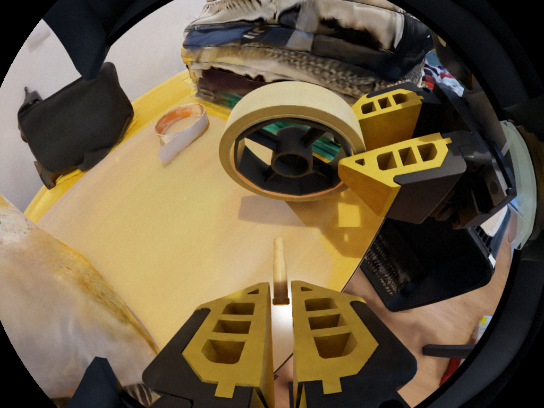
how far till the fingertips are even with the yellowish tape roll
Reply in plain English.
About 2.8 cm.
The gripper should point straight at the yellowish tape roll. How far must it move in each in-plane direction? Reply in plain English.
1.0 cm to the left and 7.9 cm up to line up with the yellowish tape roll.
Determine whether the fabric bag at x=99, y=107 is within 20 cm of the end-effector fingertips. (yes/no)
No.
